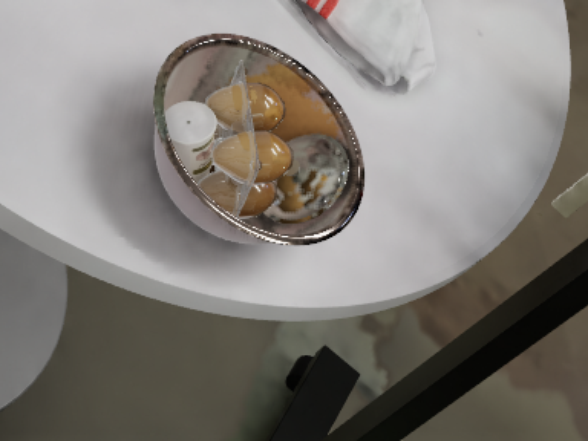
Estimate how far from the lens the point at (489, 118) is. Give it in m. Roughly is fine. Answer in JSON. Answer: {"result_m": 2.0}
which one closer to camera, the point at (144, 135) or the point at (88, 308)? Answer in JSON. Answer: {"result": "point at (144, 135)"}
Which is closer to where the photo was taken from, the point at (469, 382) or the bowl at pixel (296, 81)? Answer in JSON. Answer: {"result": "bowl at pixel (296, 81)"}
